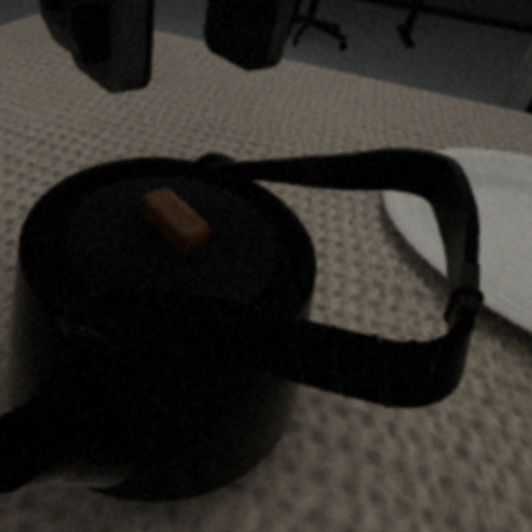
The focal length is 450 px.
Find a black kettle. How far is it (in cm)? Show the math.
Position in the image: (105, 402)
Endpoints: (9, 331), (475, 320)
Size in pixels = √((475 − 9)² + (331 − 320)²) = 466 px
Real size ≈ 9.8 cm
Distance = focal length × real size / size in pixels = 450 × 9.8 / 466 = 9.5 cm
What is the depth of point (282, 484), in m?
0.126
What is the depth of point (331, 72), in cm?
42.8
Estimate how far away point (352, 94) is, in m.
0.388
